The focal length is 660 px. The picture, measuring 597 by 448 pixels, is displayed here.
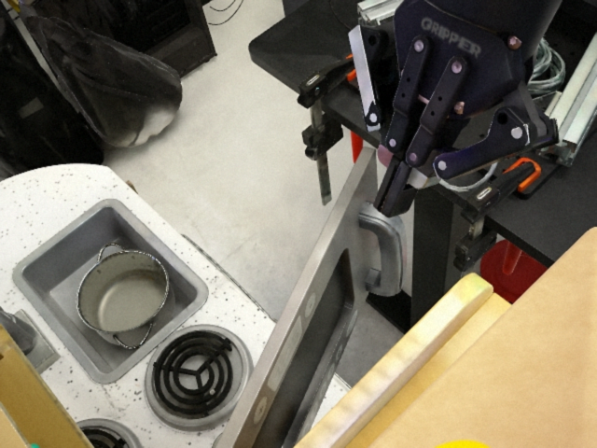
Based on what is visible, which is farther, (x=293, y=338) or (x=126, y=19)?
(x=126, y=19)

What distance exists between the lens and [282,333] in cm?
38.7

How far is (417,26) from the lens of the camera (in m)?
0.353

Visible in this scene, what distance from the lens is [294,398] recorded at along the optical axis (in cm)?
47.3

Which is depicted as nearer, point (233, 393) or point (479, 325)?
point (479, 325)

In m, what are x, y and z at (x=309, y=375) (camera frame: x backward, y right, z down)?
(-0.493, 0.008, 0.113)

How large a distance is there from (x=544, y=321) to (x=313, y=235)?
54.57 inches

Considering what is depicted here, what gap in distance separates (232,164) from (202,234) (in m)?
0.222

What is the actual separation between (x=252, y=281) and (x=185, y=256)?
0.629m

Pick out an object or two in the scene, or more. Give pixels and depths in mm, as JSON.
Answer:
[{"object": "black bag", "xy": [122, 113], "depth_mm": 1665}, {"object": "silver pot", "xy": [138, 307], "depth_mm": 956}, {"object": "microwave door", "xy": [274, 418], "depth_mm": 443}]

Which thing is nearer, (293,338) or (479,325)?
(479,325)

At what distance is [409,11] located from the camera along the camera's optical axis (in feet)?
1.162

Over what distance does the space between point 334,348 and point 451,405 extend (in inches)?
12.87

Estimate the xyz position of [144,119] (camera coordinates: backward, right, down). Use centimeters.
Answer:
(-171.9, -40.0, -27.0)

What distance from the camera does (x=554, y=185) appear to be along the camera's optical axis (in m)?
0.737

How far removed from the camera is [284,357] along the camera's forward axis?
0.396 metres

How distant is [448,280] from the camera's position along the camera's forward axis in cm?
111.5

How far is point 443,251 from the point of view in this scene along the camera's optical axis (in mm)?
1035
